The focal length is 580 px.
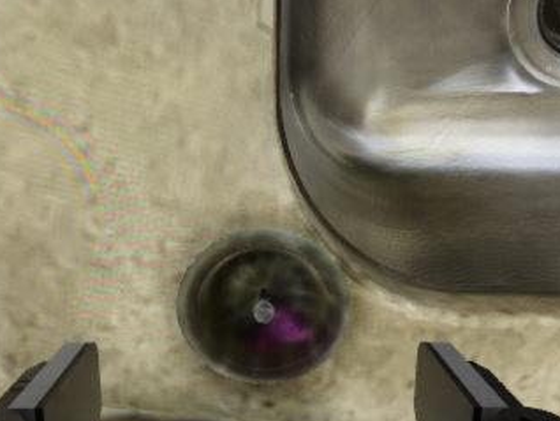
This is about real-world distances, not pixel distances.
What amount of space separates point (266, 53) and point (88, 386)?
10.5 cm

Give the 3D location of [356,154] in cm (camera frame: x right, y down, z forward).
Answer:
(4.3, -3.1, 33.8)

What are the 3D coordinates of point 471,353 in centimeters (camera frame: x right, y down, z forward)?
(6.9, 5.2, 20.8)

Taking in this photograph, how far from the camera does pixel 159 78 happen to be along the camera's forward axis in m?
0.175

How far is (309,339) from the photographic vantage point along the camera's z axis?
19.2 cm

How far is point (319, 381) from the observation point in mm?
209

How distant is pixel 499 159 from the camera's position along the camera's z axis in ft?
1.130

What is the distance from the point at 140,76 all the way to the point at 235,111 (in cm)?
3.0

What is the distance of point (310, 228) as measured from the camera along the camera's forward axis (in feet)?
0.626

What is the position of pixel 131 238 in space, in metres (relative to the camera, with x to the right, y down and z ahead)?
(-0.050, 0.010, 0.190)

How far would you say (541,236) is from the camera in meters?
0.270

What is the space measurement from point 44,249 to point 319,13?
20.4 cm

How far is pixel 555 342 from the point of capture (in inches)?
8.16

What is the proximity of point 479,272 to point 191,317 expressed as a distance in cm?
12.4

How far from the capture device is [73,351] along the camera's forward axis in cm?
13.0

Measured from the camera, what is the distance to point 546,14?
1.216ft

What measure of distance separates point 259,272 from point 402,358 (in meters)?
0.062
